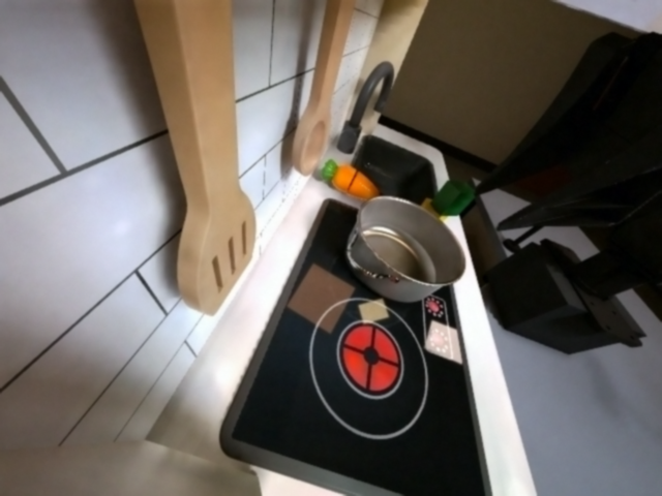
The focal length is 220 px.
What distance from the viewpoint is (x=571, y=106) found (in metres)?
0.162

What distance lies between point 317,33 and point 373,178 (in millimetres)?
389

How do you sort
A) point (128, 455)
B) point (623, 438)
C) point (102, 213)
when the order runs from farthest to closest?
point (623, 438) > point (128, 455) > point (102, 213)

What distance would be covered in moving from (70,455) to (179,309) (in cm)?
5.4

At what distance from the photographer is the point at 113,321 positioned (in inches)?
2.82

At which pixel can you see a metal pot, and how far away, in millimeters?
(398, 268), 260 millimeters

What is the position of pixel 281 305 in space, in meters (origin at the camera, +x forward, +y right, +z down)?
(0.191, -0.043, 0.051)

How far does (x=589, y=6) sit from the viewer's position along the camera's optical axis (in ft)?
0.885

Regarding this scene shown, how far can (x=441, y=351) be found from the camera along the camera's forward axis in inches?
8.16

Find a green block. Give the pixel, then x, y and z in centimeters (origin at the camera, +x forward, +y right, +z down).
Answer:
[447,198], at (28.3, 15.2, -6.4)

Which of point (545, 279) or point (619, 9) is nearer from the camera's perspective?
point (619, 9)

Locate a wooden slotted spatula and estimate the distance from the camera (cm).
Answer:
(198, 49), 3.8 cm

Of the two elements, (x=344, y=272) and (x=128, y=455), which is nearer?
(x=128, y=455)

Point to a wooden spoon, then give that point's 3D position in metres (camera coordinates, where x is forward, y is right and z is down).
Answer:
[308,156], at (0.171, -0.018, -0.072)

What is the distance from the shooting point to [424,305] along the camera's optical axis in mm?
237

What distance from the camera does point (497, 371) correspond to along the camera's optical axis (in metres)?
0.216

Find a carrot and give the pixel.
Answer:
(365, 190)

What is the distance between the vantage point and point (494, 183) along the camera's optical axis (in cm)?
21.7

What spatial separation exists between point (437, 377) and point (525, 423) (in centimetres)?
25.9

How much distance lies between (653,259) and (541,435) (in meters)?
0.280

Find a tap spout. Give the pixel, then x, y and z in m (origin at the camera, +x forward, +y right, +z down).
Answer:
(368, 87), at (0.353, 0.061, -0.262)

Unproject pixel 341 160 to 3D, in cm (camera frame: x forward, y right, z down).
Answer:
(40.0, 2.0, -16.1)

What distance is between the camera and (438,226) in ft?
0.847
